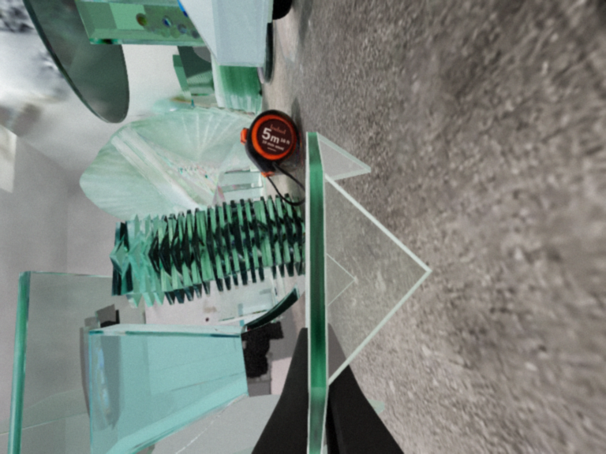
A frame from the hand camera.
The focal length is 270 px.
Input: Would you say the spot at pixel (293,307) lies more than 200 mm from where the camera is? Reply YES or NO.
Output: YES.
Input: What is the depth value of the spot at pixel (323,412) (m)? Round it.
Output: 0.08
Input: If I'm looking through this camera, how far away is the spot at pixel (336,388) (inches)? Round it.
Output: 3
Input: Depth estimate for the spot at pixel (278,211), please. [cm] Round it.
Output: 36
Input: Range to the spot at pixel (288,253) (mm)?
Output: 355
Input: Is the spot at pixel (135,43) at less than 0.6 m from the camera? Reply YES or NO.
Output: YES.
